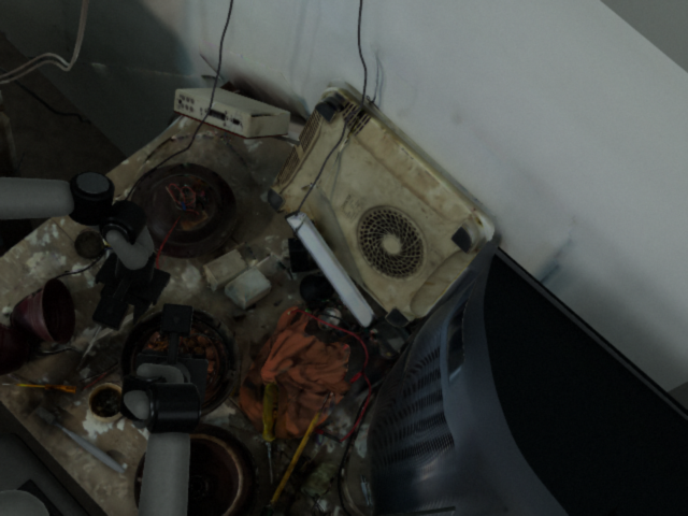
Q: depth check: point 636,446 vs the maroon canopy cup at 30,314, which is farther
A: My answer is the maroon canopy cup at 30,314.
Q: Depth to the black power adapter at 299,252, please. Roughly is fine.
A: Roughly 1.6 m.
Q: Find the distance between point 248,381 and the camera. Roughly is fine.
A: I'd estimate 1.5 m.
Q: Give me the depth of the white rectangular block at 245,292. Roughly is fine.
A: Approximately 1.6 m.
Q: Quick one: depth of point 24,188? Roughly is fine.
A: Around 1.2 m.
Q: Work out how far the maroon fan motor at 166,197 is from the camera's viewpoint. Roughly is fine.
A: Roughly 1.6 m.
